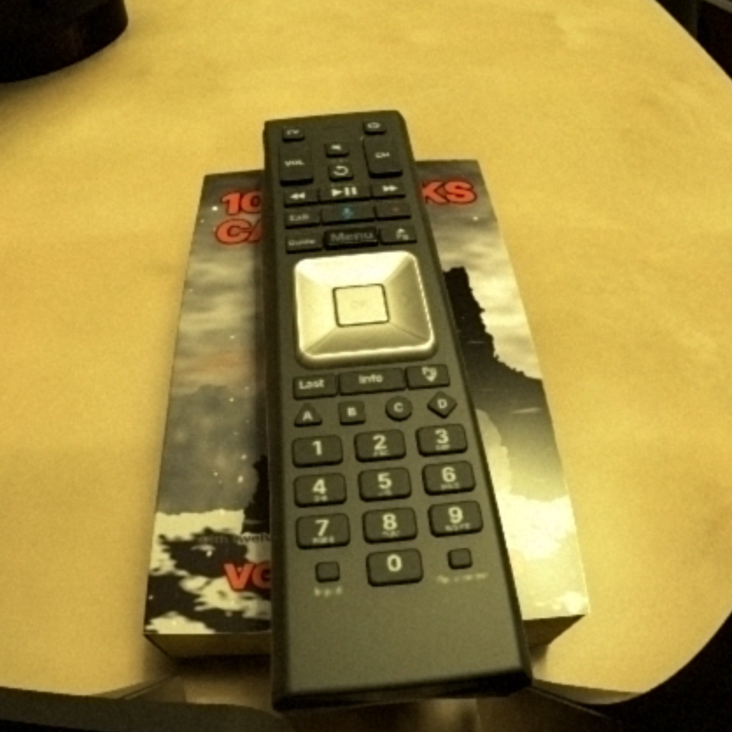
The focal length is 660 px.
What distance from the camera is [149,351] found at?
22.4 cm

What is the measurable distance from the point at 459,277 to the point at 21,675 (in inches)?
7.01

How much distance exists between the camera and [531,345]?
0.19 meters

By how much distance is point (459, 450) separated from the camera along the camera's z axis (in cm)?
13.8

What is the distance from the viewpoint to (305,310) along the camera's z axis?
161mm

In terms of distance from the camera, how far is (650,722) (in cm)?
7.0

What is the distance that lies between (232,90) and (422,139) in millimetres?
111

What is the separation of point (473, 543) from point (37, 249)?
225mm

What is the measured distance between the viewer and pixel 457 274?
0.21 m

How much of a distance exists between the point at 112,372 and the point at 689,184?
0.925 ft

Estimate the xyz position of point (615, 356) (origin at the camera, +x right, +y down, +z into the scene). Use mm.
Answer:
(92, -4, 231)

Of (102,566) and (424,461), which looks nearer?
(424,461)

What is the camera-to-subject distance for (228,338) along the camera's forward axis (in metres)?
0.19

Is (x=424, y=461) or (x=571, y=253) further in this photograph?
(x=571, y=253)

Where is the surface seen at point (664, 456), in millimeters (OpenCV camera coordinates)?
(101, 29, 206)

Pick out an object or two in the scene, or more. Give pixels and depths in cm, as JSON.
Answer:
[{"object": "table lamp", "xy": [30, 44], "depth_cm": 33.5}, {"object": "black remote control", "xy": [398, 484], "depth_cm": 13.3}]

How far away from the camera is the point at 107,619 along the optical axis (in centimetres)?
16.6

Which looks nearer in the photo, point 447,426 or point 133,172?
point 447,426
